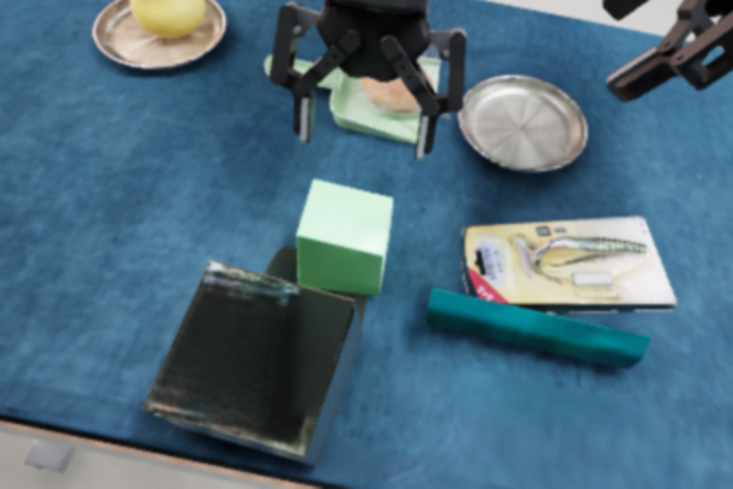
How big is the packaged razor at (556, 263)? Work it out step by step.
Real span ~ 18.4 cm
Edge pixels: (466, 263), (661, 263)
Span in the image = 661 - 466 = 195 px
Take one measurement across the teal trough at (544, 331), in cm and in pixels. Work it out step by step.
Real span ~ 17.0 cm
Edge pixels: (429, 306), (643, 353)
Span in the image = sqrt((643 - 429)**2 + (353 - 306)**2) = 219 px
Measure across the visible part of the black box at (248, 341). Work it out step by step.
Real span ~ 12.0 cm
Edge pixels: (182, 319), (348, 374)
Span in the image = sqrt((348 - 182)**2 + (374 - 319)**2) = 175 px
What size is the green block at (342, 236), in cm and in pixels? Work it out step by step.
Real span ~ 9.0 cm
Edge pixels: (334, 290), (350, 188)
Span in the image = sqrt((350 - 334)**2 + (290 - 188)**2) = 103 px
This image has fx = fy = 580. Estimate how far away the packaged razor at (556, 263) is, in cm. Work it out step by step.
Depth = focal length * real span / span in the image = 580 * 18.4 / 195 = 54.7 cm
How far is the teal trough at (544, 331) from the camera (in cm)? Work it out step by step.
Depth = focal length * real span / span in the image = 580 * 17.0 / 219 = 45.0 cm
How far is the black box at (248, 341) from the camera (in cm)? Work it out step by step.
Depth = focal length * real span / span in the image = 580 * 12.0 / 175 = 39.8 cm
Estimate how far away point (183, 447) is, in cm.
41.6
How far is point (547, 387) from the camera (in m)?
0.473
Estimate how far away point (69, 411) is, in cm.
42.3
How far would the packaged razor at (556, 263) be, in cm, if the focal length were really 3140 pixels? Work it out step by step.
Depth = focal length * real span / span in the image = 3140 * 18.4 / 195 = 296.3 cm
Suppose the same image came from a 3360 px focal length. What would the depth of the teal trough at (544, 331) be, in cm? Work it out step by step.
Depth = focal length * real span / span in the image = 3360 * 17.0 / 219 = 260.8 cm
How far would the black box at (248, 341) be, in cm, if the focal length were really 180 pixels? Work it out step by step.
Depth = focal length * real span / span in the image = 180 * 12.0 / 175 = 12.3 cm
